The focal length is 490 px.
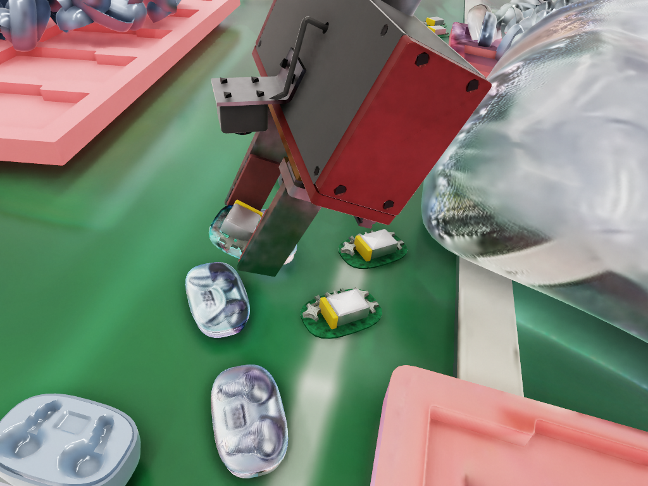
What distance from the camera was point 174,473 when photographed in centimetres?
23.1

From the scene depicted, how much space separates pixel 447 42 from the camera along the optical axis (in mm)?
803

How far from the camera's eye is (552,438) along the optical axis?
0.244 m

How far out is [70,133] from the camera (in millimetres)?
383

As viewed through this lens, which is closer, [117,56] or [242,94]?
[242,94]

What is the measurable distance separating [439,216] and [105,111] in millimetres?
308

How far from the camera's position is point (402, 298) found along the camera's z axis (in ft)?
1.100

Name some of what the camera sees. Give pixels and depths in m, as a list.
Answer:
- circuit board (336, 319): 0.300 m
- inner tray (205, 292): 0.308 m

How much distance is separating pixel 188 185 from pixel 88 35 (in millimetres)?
342

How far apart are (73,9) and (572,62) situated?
1.608ft

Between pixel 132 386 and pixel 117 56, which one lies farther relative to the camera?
pixel 117 56

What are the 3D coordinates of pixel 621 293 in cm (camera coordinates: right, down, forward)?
(16.8, 2.9, 27.3)

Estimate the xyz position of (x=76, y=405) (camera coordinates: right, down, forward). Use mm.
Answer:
(-114, 75, 225)

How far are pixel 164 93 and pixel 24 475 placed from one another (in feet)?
1.441

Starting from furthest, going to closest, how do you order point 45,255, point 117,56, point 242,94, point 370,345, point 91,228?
point 117,56 → point 91,228 → point 45,255 → point 370,345 → point 242,94

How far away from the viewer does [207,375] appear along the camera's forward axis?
0.898 ft

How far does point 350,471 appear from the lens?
0.786 ft

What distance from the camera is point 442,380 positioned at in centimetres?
24.7
